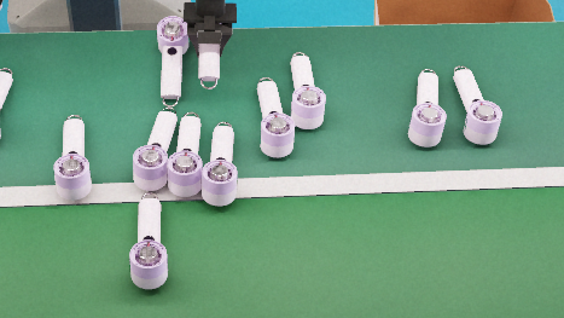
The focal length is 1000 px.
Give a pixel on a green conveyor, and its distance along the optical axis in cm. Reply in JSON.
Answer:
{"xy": [353, 311], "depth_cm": 173.3}

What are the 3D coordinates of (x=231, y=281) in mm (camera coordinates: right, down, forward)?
(-89, 214, 1750)

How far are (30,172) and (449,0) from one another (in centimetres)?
136.1

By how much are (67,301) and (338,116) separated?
64.9 centimetres

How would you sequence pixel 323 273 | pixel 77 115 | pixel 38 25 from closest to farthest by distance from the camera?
pixel 323 273, pixel 77 115, pixel 38 25

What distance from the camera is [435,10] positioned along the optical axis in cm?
277.5

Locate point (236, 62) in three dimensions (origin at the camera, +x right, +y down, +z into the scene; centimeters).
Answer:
(-9.5, -19.9, 205.5)

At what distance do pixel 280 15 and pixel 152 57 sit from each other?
1.166 meters

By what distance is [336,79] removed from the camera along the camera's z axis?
2046 mm

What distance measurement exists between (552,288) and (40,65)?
1076 millimetres

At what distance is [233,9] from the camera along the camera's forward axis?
192.9 cm

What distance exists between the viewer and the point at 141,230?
1758 mm

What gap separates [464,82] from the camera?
6.639ft

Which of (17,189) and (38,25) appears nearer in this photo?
(17,189)

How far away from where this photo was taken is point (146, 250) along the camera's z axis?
5.568 feet

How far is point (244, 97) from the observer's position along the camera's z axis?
6.564 ft

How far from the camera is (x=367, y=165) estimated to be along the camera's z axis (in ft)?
6.306

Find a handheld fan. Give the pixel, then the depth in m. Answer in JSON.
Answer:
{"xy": [309, 111], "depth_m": 1.917}
